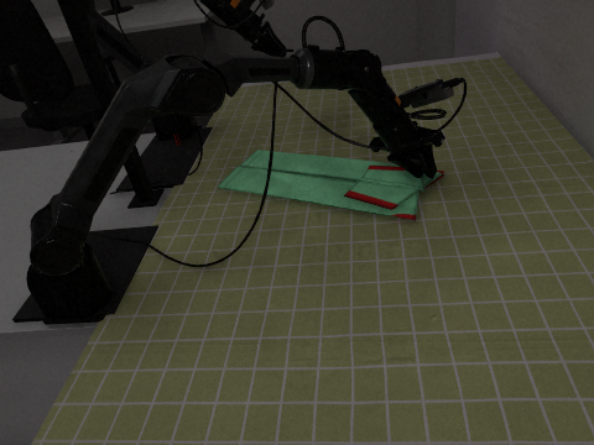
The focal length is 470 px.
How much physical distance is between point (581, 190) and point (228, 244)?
0.583 metres

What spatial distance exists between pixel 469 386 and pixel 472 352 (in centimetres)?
4.6

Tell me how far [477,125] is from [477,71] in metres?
0.336

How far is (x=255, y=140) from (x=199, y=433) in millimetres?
730

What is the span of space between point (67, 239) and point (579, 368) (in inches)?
24.63

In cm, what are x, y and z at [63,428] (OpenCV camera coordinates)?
(-26.9, 23.7, 54.8)

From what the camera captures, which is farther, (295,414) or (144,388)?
(144,388)

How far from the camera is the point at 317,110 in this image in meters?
1.203

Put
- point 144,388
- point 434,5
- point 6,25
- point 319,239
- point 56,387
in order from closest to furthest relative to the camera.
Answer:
point 144,388 < point 319,239 < point 56,387 < point 6,25 < point 434,5

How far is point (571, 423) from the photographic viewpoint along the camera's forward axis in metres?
0.466

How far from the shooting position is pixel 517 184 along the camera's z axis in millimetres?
810

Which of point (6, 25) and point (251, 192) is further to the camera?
point (6, 25)

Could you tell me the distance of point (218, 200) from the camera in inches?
35.91

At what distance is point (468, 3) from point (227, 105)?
0.958 metres

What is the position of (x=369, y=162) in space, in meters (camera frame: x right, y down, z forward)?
(0.142, -0.117, 0.928)

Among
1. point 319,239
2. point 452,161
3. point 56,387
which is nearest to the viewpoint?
point 319,239

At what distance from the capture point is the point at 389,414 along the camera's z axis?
50.2 centimetres

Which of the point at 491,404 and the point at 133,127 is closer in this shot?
the point at 491,404

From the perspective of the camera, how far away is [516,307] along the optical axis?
1.950 ft

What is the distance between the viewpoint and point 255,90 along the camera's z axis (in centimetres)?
139.2

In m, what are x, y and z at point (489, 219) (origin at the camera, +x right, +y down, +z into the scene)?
(0.302, -0.005, 0.745)

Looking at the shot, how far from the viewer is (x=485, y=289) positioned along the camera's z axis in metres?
0.625

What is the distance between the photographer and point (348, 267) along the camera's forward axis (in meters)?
0.701
